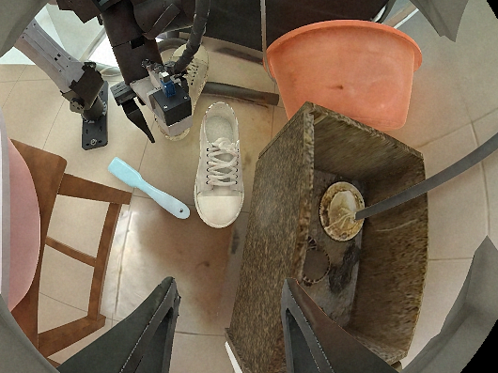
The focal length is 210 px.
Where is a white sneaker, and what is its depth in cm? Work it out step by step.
Pixel: (217, 166)
Edge pixels: (219, 102), (219, 227)
Size in pixels = 227 - 102 = 125 px
Physical size ≈ 25.9 cm
Distance from the camera = focal length · physical size / size in pixels = 210 · 25.9 / 125 = 43.5 cm
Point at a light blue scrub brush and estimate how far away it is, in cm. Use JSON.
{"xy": [127, 175], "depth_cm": 42.4}
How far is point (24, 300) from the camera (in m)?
0.136
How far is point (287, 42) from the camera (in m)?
0.348
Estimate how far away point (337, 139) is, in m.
0.357
